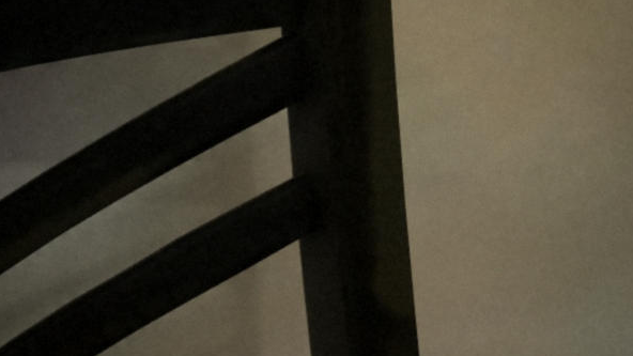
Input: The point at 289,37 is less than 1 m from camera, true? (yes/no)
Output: Yes.
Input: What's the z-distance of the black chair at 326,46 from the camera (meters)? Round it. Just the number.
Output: 0.69
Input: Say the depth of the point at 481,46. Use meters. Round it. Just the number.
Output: 0.94
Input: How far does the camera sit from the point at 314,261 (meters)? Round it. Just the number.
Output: 0.73
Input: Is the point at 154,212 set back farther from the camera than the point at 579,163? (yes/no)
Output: No.
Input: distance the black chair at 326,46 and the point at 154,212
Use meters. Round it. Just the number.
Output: 0.20
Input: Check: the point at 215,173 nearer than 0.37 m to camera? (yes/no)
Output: No.
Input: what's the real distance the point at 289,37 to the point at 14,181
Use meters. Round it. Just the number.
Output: 0.17
